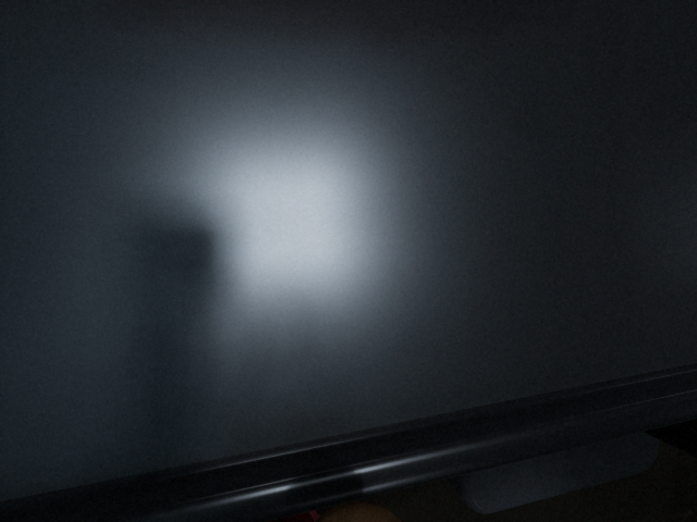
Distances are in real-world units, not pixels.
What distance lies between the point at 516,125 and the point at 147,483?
278 mm

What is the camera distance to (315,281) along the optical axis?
9.22 inches

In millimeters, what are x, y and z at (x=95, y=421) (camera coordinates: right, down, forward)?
(-122, 77, 211)

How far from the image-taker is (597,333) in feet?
0.93

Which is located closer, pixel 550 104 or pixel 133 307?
pixel 133 307

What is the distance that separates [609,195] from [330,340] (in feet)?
0.65

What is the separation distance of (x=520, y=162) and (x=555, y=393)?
0.478 ft

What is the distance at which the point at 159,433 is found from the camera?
219 mm

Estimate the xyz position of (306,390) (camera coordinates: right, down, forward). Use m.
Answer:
(-0.023, 0.070, 0.236)

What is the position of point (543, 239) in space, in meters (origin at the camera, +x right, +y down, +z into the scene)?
(0.120, -0.013, 0.269)

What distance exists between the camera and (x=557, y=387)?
277 mm

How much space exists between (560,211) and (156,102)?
23.5 cm

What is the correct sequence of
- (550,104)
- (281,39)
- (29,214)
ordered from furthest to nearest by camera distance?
(550,104) → (281,39) → (29,214)

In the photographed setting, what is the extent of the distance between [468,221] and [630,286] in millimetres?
125

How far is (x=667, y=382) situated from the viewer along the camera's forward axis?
29.1cm

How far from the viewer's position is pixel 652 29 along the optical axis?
28.0 centimetres

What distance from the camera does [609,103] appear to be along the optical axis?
275 millimetres

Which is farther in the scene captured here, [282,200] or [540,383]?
[540,383]

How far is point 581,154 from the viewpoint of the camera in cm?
27.2

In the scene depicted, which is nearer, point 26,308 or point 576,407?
point 26,308

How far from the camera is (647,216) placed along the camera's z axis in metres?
0.29

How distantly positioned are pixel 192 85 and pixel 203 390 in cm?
15.2

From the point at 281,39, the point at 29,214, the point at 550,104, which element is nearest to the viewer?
the point at 29,214
